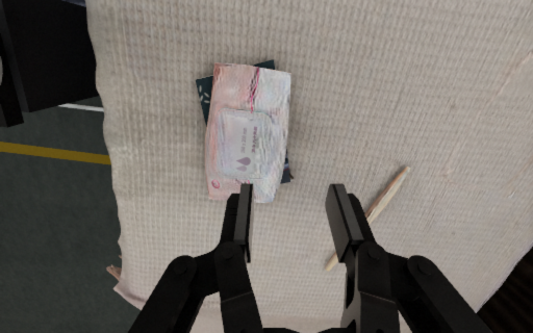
Distance of the tapered wooden stick located at (385, 195) from the lens? (in metres) No need to be exact.
Answer:
0.36m
Is pixel (127, 266) inside 0.6m of the manipulator's finger tips?
Answer:
Yes
to reach pixel (493, 98) do the jaws go right?
Answer:
Yes
